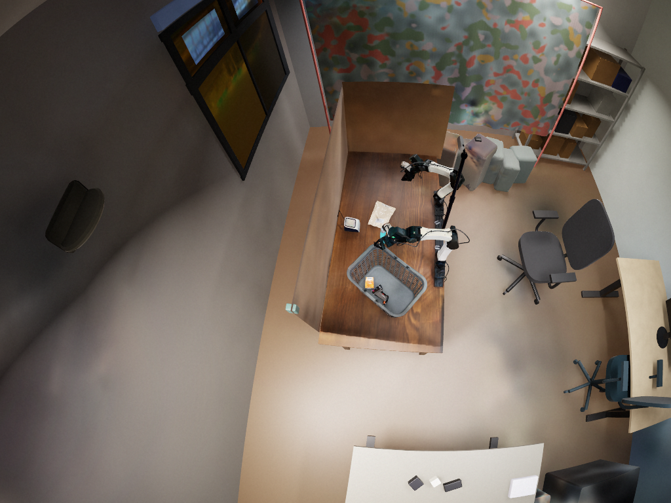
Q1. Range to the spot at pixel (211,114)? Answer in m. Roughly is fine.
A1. 1.6 m

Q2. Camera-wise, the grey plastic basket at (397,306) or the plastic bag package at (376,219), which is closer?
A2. the grey plastic basket

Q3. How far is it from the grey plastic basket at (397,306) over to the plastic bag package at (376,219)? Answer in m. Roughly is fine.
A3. 0.7 m

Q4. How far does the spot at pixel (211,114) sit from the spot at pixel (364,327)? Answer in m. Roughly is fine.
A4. 1.7 m

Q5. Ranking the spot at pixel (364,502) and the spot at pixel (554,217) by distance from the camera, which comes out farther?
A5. the spot at pixel (554,217)

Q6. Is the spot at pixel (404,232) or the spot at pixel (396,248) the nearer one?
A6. the spot at pixel (404,232)

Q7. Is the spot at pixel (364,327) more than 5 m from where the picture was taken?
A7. no

